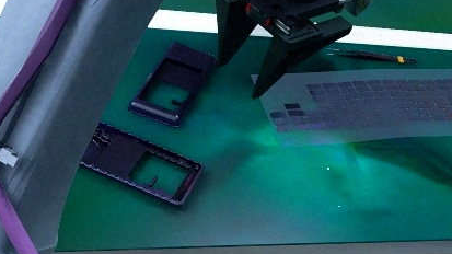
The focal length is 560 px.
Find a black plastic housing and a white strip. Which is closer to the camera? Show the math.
Black plastic housing: pixel (180, 68), depth ≈ 62.3 cm
White strip: pixel (443, 39), depth ≈ 79.2 cm
Compare the depths: 62.3 < 79.2
Closer to the camera: black plastic housing
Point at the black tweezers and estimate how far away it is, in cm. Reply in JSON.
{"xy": [387, 58], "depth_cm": 72.1}
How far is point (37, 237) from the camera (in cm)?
27.0
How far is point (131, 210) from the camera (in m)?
0.49
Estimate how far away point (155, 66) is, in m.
0.61
